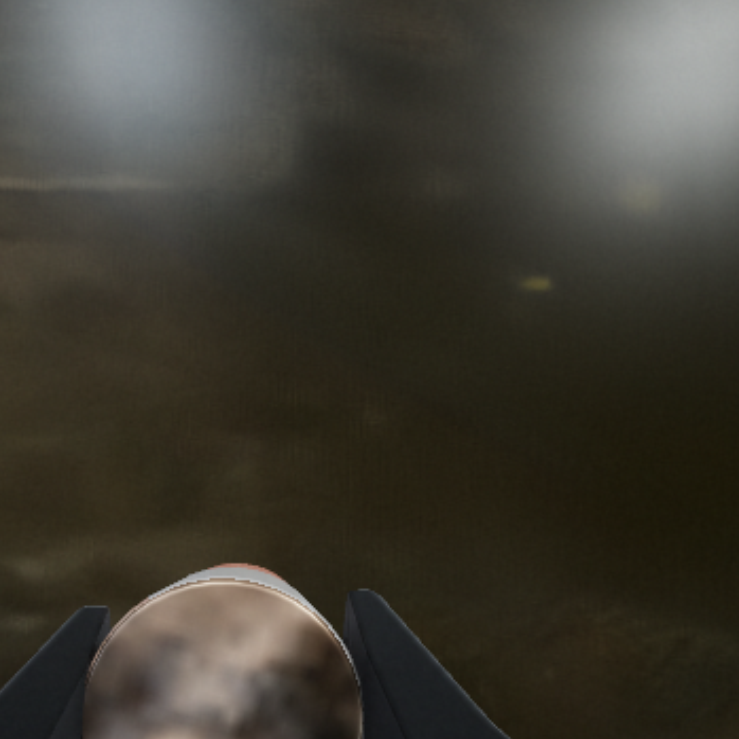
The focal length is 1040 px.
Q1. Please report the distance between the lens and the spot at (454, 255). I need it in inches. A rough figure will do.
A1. 11

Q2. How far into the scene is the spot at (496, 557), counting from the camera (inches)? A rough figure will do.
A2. 10

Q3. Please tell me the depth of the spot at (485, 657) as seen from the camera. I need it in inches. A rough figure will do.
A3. 10

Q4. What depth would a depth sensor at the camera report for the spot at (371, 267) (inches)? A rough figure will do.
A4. 10

